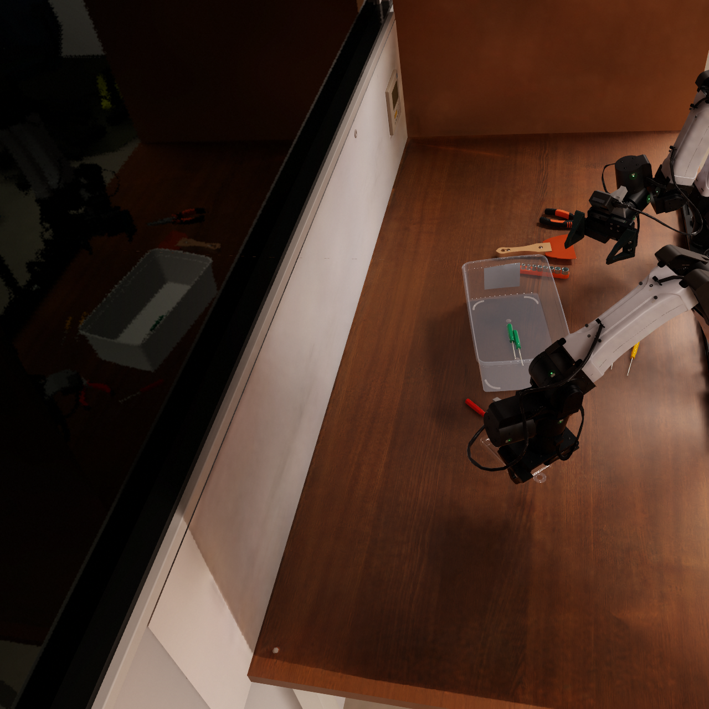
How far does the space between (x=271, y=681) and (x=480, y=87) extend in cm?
164.5

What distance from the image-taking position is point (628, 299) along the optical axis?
1021mm

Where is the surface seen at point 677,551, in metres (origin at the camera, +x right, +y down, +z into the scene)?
(0.520, 0.318, 1.173)

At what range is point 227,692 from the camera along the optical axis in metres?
1.057

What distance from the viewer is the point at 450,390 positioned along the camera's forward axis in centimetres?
148.2

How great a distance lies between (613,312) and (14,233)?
767 millimetres

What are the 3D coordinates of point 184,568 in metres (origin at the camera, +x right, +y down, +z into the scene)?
(-0.210, 0.265, 0.900)

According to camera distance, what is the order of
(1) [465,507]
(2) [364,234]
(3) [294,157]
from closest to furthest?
(1) [465,507], (3) [294,157], (2) [364,234]

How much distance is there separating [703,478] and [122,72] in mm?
1106

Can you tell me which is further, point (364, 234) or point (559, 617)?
point (364, 234)

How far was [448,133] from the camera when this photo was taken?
219.1 centimetres

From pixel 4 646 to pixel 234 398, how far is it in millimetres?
441

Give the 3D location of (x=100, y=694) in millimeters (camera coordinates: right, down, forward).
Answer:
(-262, 351, 752)

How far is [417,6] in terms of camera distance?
6.333 ft

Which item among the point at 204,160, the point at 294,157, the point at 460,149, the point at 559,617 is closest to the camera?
the point at 204,160

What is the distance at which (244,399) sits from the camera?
1063 mm

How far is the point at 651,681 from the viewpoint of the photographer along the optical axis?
1.042m

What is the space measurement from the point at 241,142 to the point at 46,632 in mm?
743

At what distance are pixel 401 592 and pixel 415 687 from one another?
152 millimetres

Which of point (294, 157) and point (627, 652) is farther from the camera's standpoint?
point (294, 157)

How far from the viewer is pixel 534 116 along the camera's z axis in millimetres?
2097

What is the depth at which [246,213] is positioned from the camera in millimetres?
1167

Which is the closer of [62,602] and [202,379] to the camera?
[62,602]
